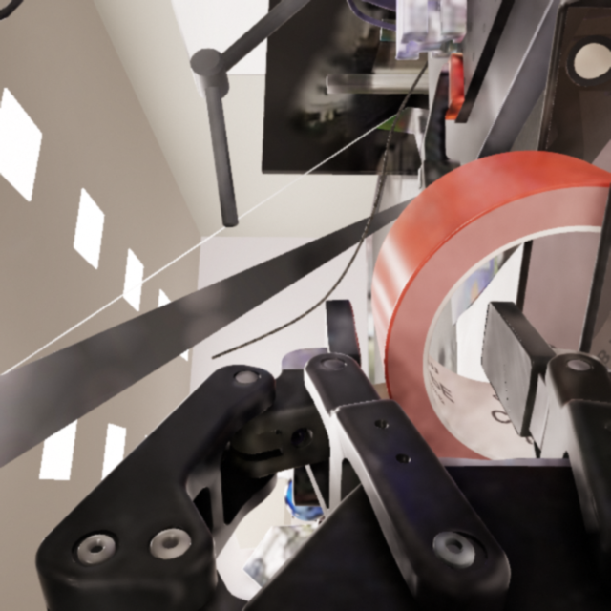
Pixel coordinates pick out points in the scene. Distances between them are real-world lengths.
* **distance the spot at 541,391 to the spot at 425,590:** 75 mm.
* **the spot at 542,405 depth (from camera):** 132 mm.
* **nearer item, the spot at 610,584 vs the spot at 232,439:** The spot at 610,584.
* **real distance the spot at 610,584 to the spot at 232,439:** 73 mm.
